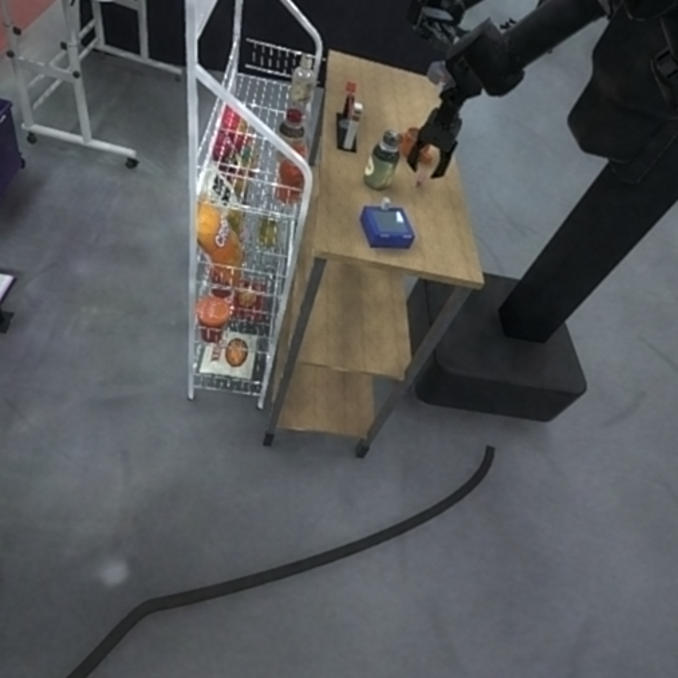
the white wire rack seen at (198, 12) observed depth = 0.84 meters
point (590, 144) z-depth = 1.26 meters
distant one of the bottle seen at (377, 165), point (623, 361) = point (623, 361)
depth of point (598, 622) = 1.62 meters
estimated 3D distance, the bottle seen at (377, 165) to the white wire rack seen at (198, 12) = 0.47 meters
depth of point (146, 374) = 1.77 meters
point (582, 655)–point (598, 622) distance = 0.13 meters
